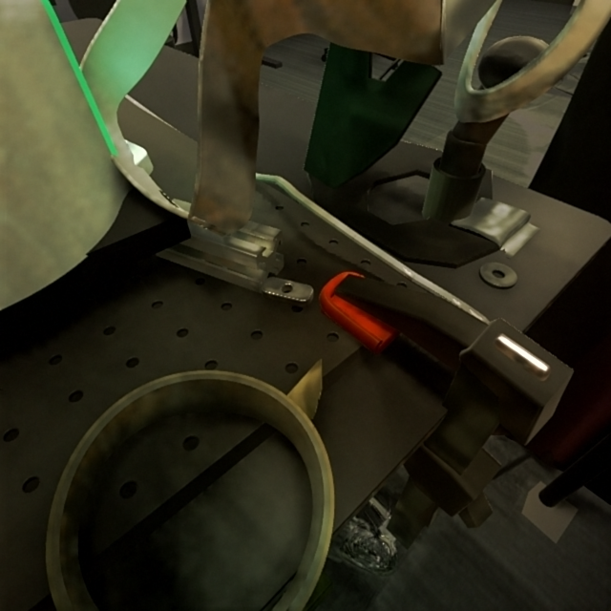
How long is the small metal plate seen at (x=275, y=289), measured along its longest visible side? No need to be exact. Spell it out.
three centimetres
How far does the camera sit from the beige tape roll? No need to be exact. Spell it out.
fourteen centimetres
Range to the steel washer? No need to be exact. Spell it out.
twenty-three centimetres
